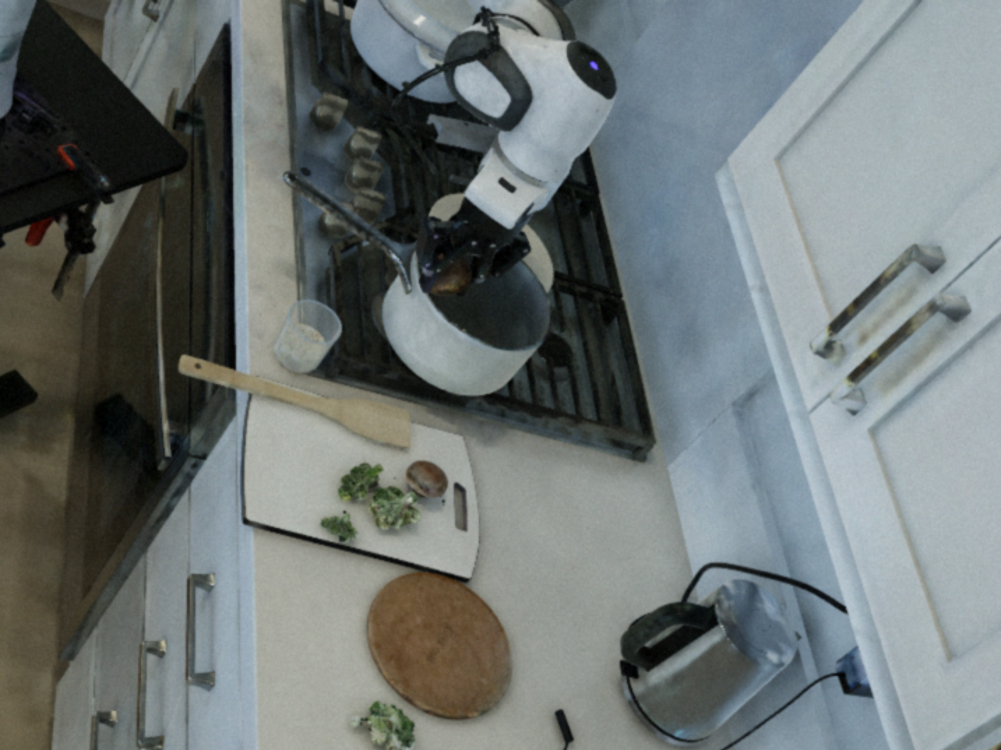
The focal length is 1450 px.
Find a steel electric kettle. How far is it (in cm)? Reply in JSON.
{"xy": [663, 654], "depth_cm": 170.9}
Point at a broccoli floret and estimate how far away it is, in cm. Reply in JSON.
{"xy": [394, 740], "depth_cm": 152.3}
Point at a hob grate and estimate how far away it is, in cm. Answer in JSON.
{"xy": [607, 300], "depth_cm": 216.0}
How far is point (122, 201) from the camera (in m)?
2.724
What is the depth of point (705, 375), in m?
2.041
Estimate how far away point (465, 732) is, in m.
1.605
